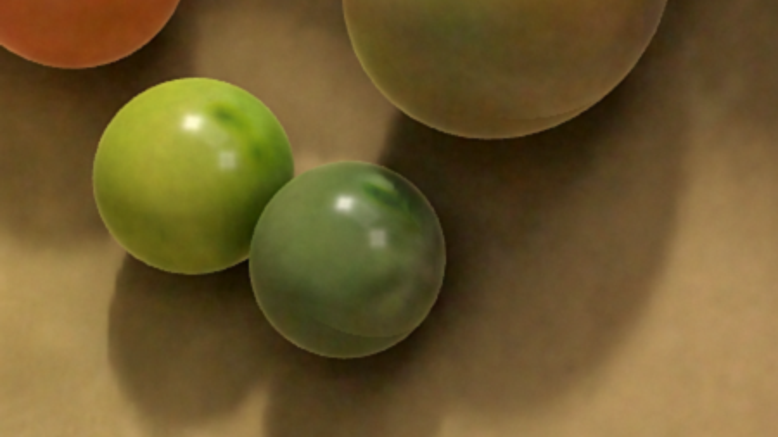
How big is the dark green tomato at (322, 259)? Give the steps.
True size ≈ 3.2 cm
Edge pixels: (248, 259), (445, 259)
Size in pixels = 445 - 248 = 197 px
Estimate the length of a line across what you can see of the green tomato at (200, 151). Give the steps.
True size ≈ 3.3 cm
Edge pixels: (138, 258), (238, 88)
Size in pixels = √((238 - 138)² + (258 - 88)²) = 197 px
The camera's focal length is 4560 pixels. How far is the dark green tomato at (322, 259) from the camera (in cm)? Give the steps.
Depth = focal length × true size / size in pixels = 4560 × 3.2 / 197 = 74.1 cm
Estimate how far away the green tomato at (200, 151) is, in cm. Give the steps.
Depth = focal length × true size / size in pixels = 4560 × 3.3 / 197 = 76.4 cm
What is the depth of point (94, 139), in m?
0.793
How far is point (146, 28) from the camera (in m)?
0.779
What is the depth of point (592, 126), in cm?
77.0
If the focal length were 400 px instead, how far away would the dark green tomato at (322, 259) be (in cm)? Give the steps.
Depth = focal length × true size / size in pixels = 400 × 3.2 / 197 = 6.5 cm
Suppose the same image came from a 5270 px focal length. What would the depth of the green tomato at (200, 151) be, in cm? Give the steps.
Depth = focal length × true size / size in pixels = 5270 × 3.3 / 197 = 88.3 cm
